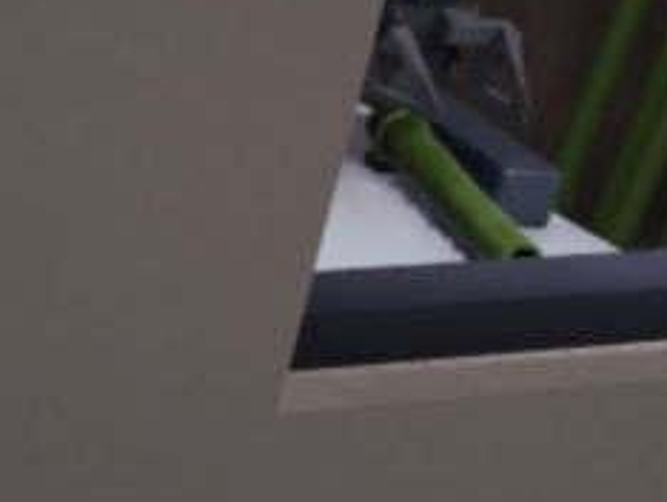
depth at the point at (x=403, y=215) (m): 4.11
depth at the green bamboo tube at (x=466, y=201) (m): 4.06
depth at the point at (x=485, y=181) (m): 4.14
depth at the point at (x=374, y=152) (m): 4.21
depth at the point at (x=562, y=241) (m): 4.15
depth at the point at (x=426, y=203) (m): 4.16
